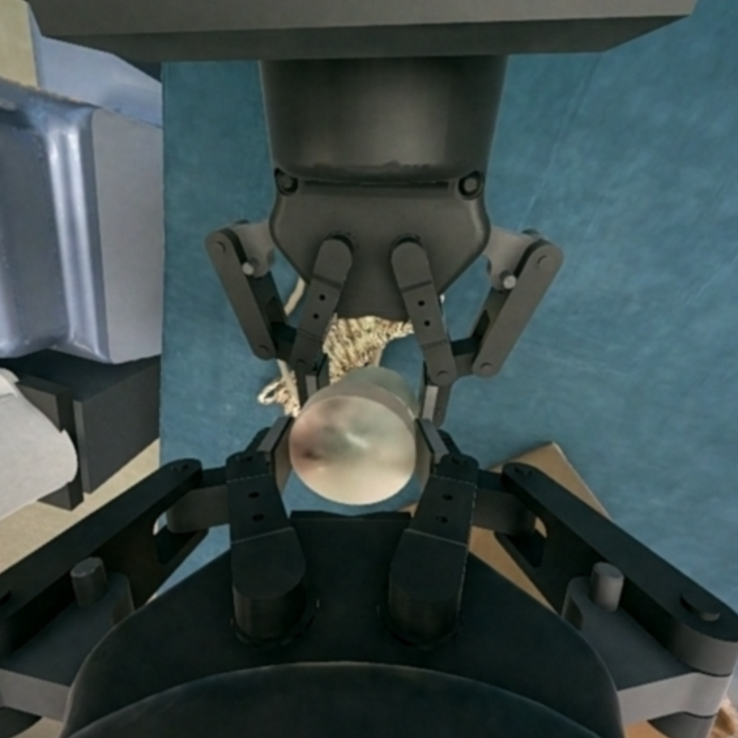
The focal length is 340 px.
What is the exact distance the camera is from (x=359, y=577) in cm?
6.5

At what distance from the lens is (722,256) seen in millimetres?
254

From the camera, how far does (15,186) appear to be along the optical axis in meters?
0.292

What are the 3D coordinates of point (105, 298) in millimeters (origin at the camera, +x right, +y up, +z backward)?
(-301, 79, -379)

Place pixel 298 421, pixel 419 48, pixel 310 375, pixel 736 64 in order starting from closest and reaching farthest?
pixel 419 48
pixel 298 421
pixel 310 375
pixel 736 64

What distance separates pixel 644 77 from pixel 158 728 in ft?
1.124

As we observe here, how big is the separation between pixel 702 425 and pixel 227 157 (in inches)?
17.73

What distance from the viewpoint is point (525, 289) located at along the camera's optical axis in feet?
0.429

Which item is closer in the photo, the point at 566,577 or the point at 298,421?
the point at 566,577

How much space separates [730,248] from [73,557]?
387 millimetres

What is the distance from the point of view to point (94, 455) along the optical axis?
407 mm

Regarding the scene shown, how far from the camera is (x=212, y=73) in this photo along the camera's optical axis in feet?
0.798

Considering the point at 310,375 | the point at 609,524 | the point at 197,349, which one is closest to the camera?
the point at 609,524

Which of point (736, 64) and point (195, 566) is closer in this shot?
point (736, 64)

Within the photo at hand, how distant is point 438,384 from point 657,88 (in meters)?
0.244

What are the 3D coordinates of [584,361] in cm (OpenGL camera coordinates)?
(18.0, 0.6, -29.1)

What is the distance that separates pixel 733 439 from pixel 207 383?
0.484m

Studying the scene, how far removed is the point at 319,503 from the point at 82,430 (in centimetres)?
28.6

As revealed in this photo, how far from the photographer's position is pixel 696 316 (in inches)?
10.65

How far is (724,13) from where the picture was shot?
210mm

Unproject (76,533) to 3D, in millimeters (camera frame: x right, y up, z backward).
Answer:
(-66, -37, -72)

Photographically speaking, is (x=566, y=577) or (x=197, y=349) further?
(x=197, y=349)

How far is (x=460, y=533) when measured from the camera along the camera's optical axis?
7.0 centimetres
